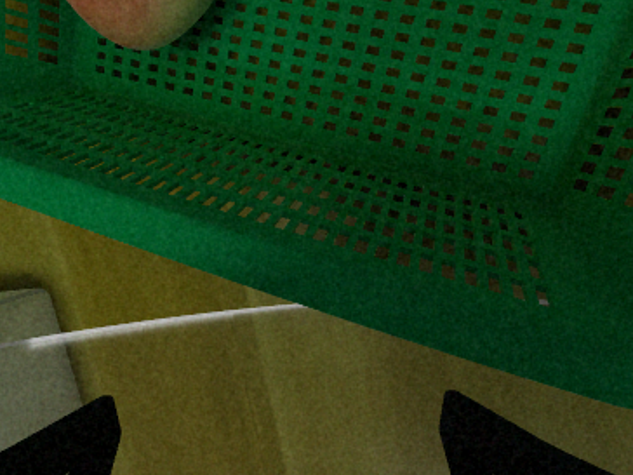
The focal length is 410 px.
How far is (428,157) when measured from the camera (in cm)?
21.3

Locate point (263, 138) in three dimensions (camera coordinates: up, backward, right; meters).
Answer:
(0.050, -0.226, -0.030)

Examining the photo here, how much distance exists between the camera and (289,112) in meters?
0.225

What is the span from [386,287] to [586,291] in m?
0.068

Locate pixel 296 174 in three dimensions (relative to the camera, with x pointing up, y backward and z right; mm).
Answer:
(26, -189, -11)

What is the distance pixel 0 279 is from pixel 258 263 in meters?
0.293

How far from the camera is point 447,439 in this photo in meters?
0.107

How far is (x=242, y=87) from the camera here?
0.229 m

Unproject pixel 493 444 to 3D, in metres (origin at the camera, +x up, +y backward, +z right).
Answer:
(-0.043, -0.084, 0.035)

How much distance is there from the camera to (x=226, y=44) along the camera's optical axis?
228mm

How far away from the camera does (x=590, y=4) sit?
0.195m

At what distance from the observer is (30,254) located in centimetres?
29.7

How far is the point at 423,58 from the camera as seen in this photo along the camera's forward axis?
214mm

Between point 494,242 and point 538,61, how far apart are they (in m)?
0.095

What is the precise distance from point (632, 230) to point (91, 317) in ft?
1.039

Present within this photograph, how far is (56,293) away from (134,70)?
0.575 feet

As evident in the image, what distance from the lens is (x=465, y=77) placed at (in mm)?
205
